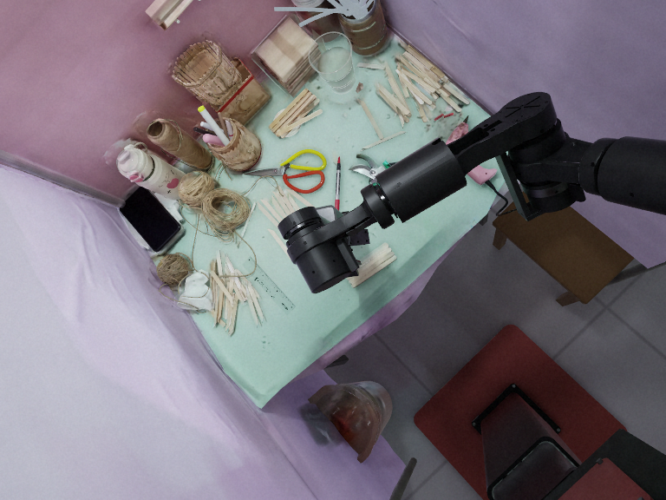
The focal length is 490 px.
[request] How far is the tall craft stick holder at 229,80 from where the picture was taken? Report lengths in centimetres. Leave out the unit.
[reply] 103
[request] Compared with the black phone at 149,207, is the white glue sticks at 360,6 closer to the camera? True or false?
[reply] true
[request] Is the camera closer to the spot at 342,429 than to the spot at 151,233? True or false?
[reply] false
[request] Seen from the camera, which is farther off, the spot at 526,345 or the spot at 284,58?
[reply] spot at 526,345
